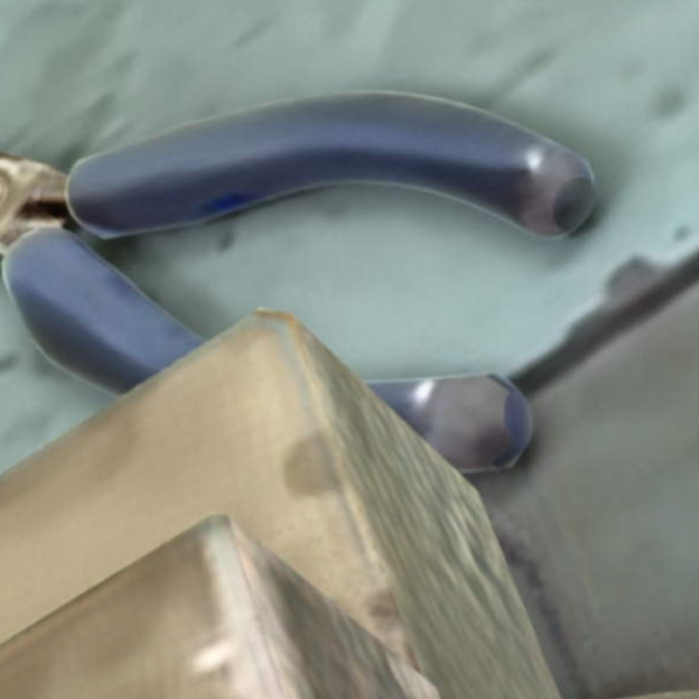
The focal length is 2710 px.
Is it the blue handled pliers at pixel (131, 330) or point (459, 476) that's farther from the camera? blue handled pliers at pixel (131, 330)
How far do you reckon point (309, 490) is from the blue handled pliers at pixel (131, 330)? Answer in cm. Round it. 14
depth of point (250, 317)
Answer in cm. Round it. 30
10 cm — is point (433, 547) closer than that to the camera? nope
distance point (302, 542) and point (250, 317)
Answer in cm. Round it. 3
